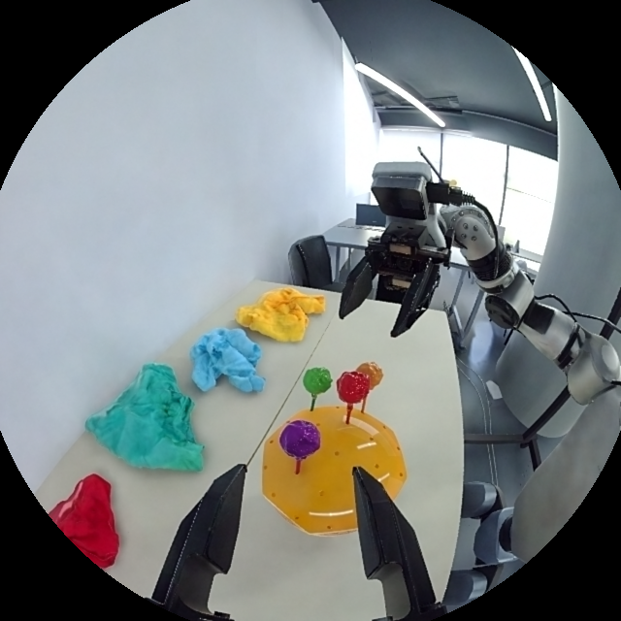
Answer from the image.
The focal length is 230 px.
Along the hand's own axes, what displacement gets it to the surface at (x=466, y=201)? Move the gripper 4.7 in right, 5.6 in up and 2.9 in forward.
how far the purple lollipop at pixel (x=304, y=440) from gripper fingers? About 1.5 in.
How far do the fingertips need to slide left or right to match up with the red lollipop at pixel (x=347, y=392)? From here, 1.3 in right.
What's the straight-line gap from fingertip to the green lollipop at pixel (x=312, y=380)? roughly 4.3 in
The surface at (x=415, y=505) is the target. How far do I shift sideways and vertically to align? Jog 7.3 in right and 11.5 in down.
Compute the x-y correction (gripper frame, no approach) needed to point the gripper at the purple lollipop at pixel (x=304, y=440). To line the gripper up with the purple lollipop at pixel (x=304, y=440) in its own frame, it should move 0.1 in right and 0.5 in down.
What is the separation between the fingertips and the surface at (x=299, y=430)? Something like 1.6 in.
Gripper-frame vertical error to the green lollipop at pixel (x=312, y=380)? The up/down offset of the green lollipop at pixel (x=312, y=380) from the tool axis, in the tool frame, is 0.5 in down.
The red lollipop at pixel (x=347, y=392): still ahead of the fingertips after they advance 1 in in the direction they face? yes
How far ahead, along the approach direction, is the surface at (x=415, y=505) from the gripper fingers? Around 4.5 in forward.
